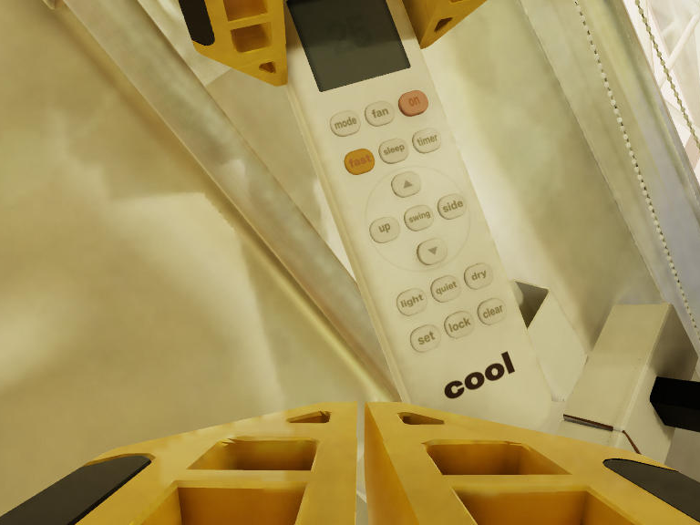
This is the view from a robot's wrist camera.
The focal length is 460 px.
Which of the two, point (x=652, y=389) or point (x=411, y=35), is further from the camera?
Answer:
point (x=652, y=389)
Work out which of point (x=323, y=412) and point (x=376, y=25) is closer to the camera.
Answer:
point (x=323, y=412)
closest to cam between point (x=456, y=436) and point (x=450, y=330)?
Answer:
point (x=456, y=436)
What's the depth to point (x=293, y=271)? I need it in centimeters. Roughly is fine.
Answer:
around 21cm
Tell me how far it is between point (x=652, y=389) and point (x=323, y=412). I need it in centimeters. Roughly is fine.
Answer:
around 37cm
